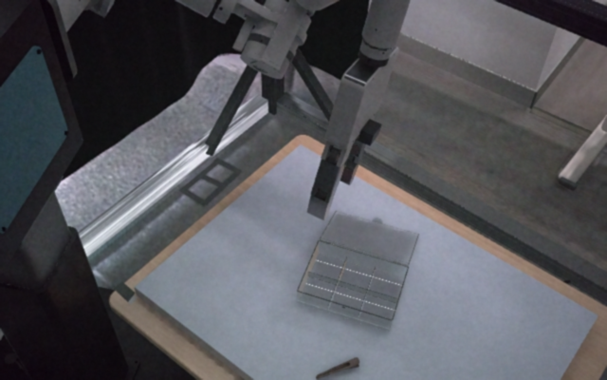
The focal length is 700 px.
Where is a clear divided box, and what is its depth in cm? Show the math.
Location: (355, 297)
Edges: (313, 253), (404, 281)
Span in pixels = sqrt((404 - 313)**2 + (281 - 253)**2) = 95 px
Real span ~ 18.3 cm
Distance from the camera = focal length * real span / span in pixels = 700 * 18.3 / 95 = 134.8 cm
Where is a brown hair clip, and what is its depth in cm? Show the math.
Location: (347, 365)
Edges: (321, 372), (359, 361)
Span in pixels = sqrt((359 - 321)**2 + (372 - 361)**2) = 40 px
Real span ~ 6.7 cm
Distance from the camera = focal length * real span / span in pixels = 700 * 6.7 / 40 = 117.2 cm
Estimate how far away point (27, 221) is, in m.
1.031
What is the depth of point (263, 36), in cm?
120.4
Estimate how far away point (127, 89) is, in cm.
236.9
